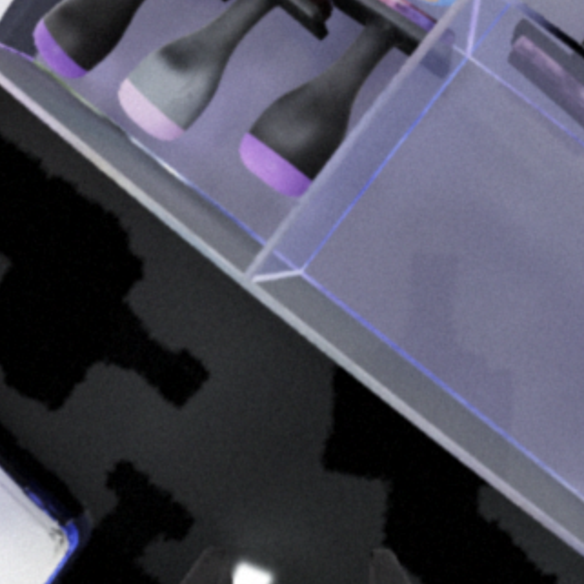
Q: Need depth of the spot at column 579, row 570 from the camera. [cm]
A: 16.5 cm
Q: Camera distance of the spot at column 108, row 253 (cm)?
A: 19.2 cm
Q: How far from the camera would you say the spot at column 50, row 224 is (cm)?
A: 19.6 cm
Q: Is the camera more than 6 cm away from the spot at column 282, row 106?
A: yes
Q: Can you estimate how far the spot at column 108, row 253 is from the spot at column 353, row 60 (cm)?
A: 9.4 cm
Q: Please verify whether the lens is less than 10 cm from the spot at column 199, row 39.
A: no
